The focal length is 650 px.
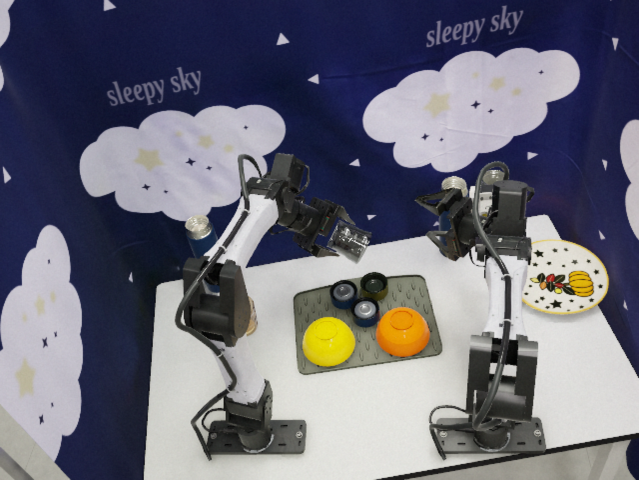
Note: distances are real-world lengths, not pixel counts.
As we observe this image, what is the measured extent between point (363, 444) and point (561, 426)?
384 millimetres

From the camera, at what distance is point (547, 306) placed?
4.756ft

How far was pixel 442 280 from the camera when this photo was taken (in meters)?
1.551

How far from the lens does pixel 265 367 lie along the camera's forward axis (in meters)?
1.445

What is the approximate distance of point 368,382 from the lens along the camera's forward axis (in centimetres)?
138.5

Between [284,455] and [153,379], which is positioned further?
[153,379]

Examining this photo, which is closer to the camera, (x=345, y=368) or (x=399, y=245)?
(x=345, y=368)

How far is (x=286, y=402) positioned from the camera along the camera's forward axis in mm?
1378

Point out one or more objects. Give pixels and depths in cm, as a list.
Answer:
- navy lid [360,312]: 147.1 cm
- yellow bowl [323,345]: 140.2 cm
- navy thermos [209,236]: 148.4 cm
- orange bowl [396,340]: 139.6 cm
- glass container [349,243]: 134.3 cm

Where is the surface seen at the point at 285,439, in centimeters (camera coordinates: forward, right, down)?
(130.0, -6.9, 39.6)

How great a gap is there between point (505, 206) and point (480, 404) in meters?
0.343

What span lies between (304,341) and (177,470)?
37.0cm

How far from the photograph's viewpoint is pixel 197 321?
3.439 ft

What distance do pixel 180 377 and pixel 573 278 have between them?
0.920m

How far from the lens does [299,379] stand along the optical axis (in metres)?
1.413

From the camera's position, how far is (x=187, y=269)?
3.374 feet

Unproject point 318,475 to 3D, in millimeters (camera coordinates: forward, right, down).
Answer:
(1258, -3, 453)
